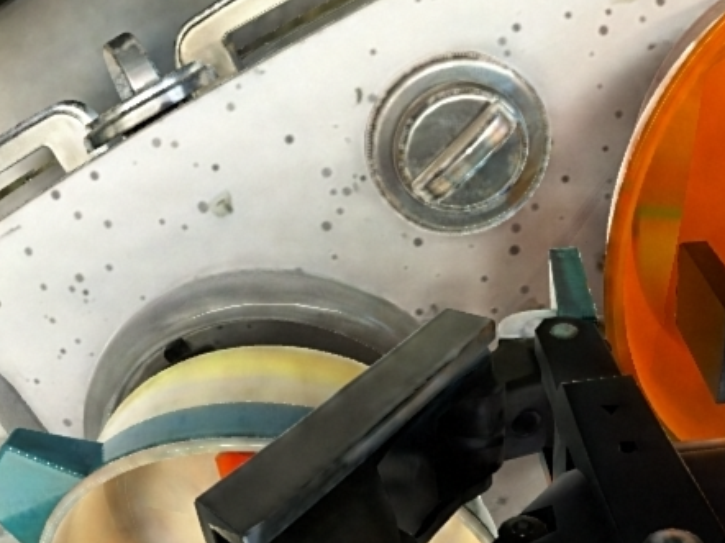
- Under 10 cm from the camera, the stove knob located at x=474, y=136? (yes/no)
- no
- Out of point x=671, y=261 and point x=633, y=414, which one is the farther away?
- point x=671, y=261
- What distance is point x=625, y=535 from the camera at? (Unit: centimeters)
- 7.2 cm
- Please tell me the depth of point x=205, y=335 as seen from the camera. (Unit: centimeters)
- 22.6 cm
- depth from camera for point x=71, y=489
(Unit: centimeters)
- 16.1 cm
